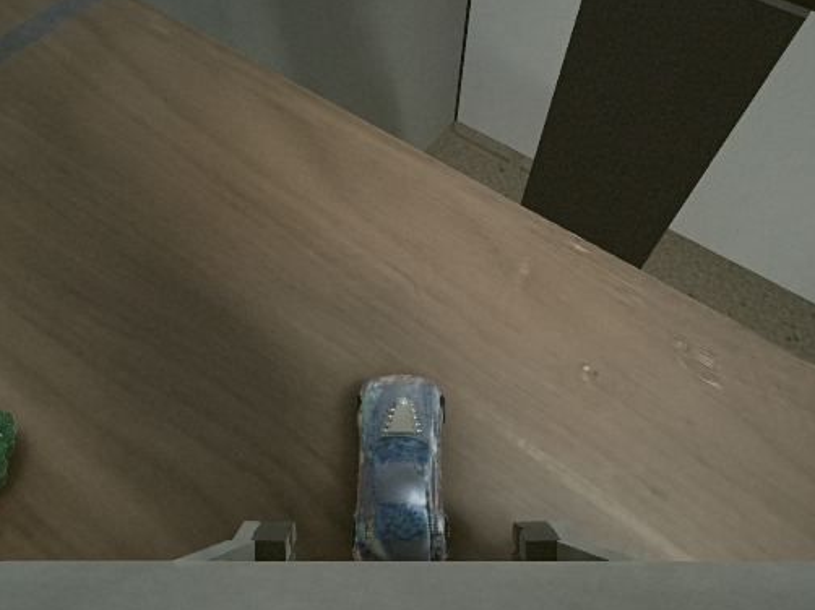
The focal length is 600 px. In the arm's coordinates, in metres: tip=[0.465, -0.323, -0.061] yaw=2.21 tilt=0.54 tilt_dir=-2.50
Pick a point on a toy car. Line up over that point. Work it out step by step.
Toy car: pixel (413, 422)
Spot straight below the gripper: (402, 554)
Offset right in the picture ≈ 0.004 m
Offset up in the picture ≈ 0.046 m
Picture right, in the arm's axes = (cos(yaw), sin(yaw)) = (cos(2.21), sin(2.21)) = (-0.597, 0.803)
Picture up, in the arm's axes = (-sin(yaw), cos(yaw)) = (-0.803, -0.597)
Move = offset right * picture right + offset up * picture up = 0.004 * (-0.597, 0.803) + 0.046 * (-0.803, -0.597) = (-0.039, -0.024) m
New position = tip + move = (0.465, -0.323) + (-0.039, -0.024) = (0.426, -0.347) m
Distance to move = sqrt((-0.039)^2 + (-0.024)^2) = 0.046 m
Lined up before the move (within 0.02 m)? 0.046 >= 0.02, so no
